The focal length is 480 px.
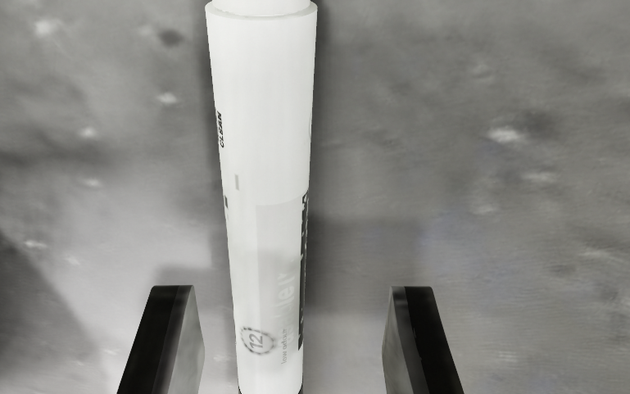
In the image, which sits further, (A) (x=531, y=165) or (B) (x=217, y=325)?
(B) (x=217, y=325)

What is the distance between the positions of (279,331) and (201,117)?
0.046m

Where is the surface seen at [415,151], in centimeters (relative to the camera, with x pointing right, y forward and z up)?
(1.9, 9.2, 0.9)

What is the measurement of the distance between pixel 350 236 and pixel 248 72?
1.92 inches

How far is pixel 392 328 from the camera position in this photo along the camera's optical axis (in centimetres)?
8.4

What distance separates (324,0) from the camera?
0.077 m

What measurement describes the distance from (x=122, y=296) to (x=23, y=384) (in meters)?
0.061

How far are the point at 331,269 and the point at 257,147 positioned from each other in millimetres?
45

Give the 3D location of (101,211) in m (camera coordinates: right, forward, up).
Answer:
(-0.049, 0.108, -0.003)

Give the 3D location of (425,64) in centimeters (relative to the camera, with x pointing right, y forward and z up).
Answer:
(1.9, 8.2, 2.3)

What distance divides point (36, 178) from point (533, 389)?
13.2 centimetres

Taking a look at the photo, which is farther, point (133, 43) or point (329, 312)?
point (329, 312)

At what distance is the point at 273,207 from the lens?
0.082m

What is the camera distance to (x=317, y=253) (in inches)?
4.29

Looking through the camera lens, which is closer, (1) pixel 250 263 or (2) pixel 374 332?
(1) pixel 250 263

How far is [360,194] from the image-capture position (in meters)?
0.099

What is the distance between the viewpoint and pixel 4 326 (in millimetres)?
136

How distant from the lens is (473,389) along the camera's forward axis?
131 mm

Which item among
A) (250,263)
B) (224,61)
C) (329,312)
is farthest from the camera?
(329,312)

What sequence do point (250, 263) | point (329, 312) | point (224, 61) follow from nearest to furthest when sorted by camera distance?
point (224, 61) → point (250, 263) → point (329, 312)

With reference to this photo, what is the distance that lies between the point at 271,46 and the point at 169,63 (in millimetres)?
29

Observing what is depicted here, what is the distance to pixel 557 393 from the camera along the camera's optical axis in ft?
0.423

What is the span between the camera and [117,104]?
0.301 feet
